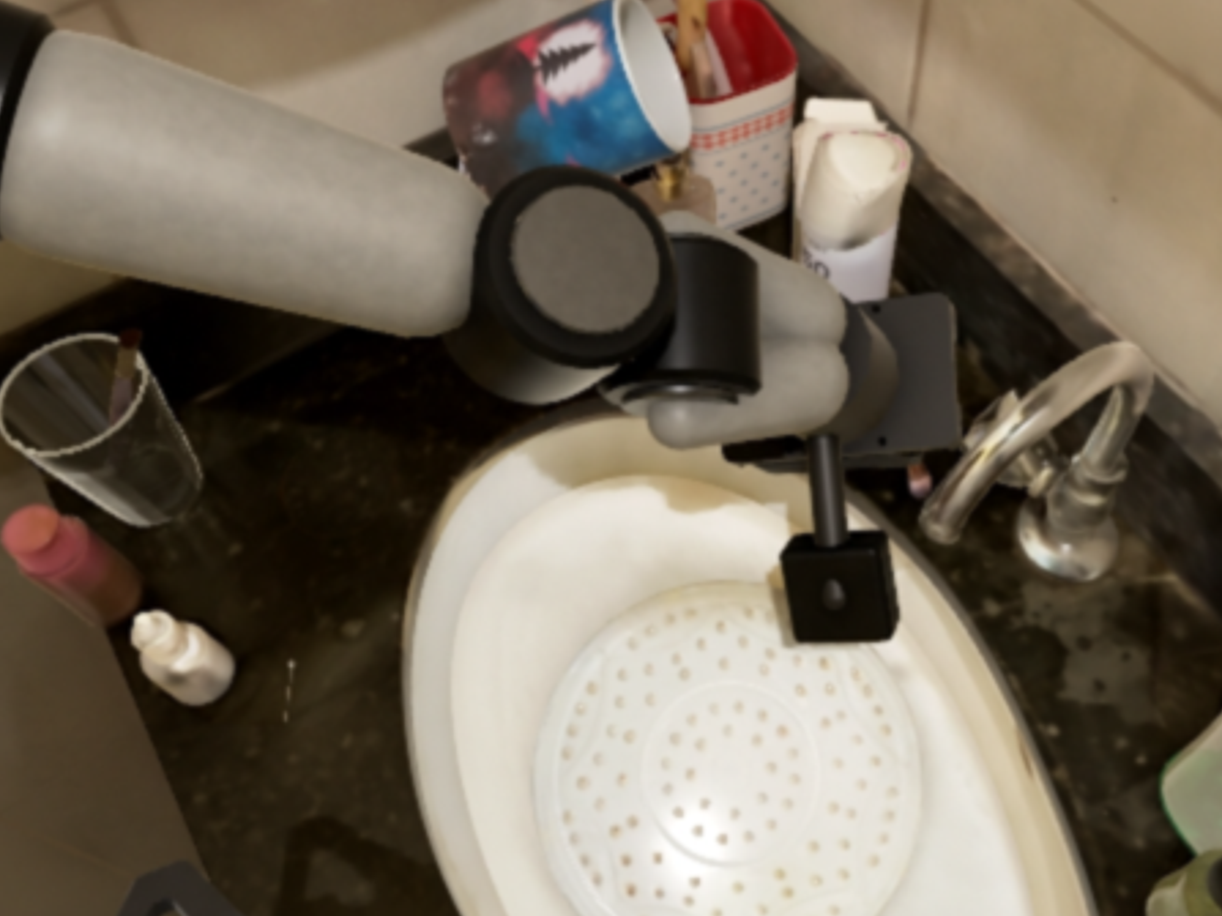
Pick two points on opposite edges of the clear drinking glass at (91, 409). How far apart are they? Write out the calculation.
True size ≈ 10.2 cm
Opposite edges: (20, 363), (199, 480)
Apparent size = √((199 − 20)² + (480 − 363)²) = 214 px
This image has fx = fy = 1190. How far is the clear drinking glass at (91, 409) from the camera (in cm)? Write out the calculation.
Depth = focal length × true size ÷ apparent size = 1190 × 10.2 ÷ 214 = 56.7 cm
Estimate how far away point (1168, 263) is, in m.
0.513
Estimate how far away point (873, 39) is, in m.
0.623
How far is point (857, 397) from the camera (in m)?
0.456
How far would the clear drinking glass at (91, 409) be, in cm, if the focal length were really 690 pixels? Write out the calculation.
Depth = focal length × true size ÷ apparent size = 690 × 10.2 ÷ 214 = 32.9 cm
